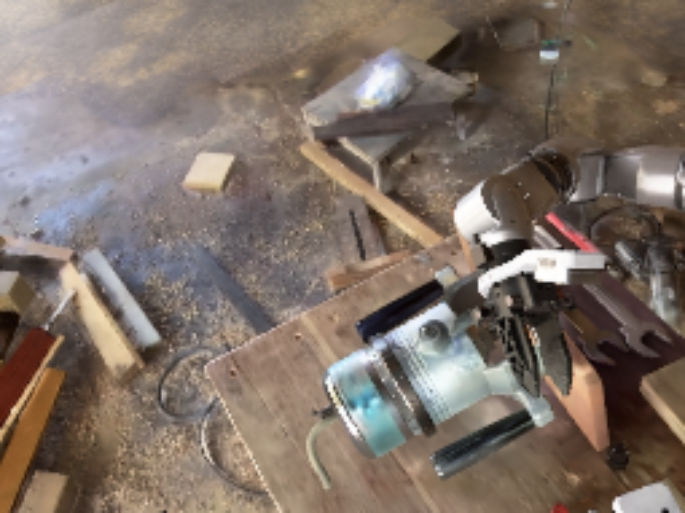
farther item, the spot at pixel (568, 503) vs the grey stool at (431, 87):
The grey stool at (431, 87).
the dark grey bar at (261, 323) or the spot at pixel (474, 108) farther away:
The spot at pixel (474, 108).
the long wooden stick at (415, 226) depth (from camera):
7.3 feet.
